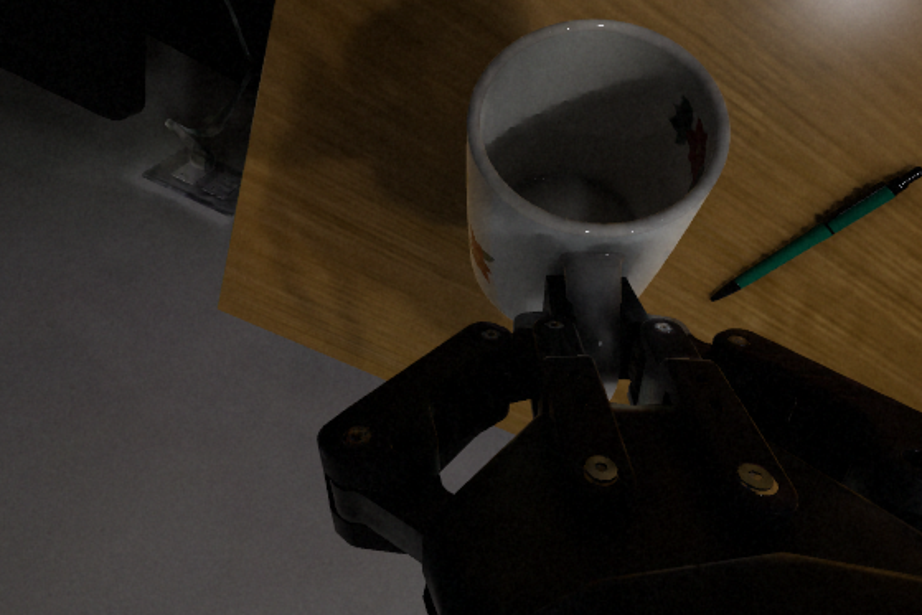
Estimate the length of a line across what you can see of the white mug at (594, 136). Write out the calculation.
True span ≈ 12.7 cm
Opposite edges: (507, 316), (647, 28)
Apparent span = √((647 − 507)² + (316 − 28)²) = 320 px
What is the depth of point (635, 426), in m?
0.093
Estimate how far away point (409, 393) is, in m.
0.099
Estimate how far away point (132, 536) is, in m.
0.396
